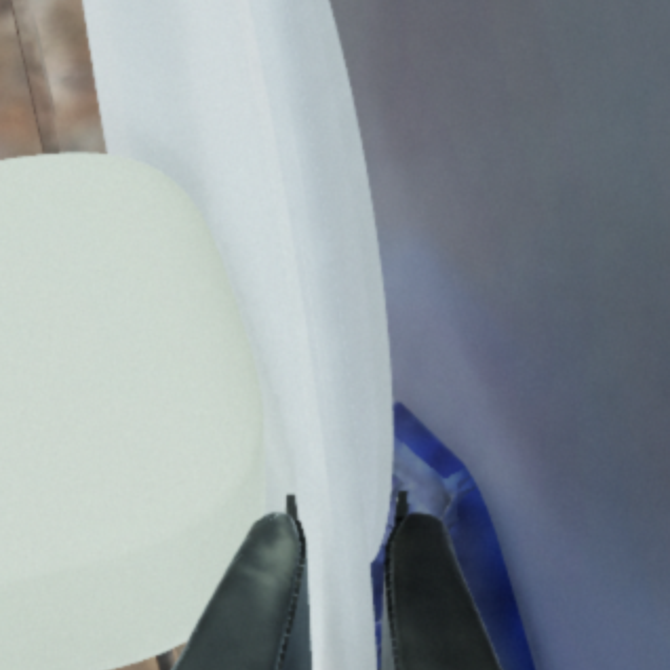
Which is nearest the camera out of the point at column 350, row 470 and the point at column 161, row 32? the point at column 350, row 470
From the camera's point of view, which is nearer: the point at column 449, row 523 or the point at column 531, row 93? the point at column 531, row 93
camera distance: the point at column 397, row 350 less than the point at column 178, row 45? no
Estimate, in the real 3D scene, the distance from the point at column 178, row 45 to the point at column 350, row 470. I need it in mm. 120 millimeters
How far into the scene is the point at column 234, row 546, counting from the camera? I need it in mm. 188 millimeters
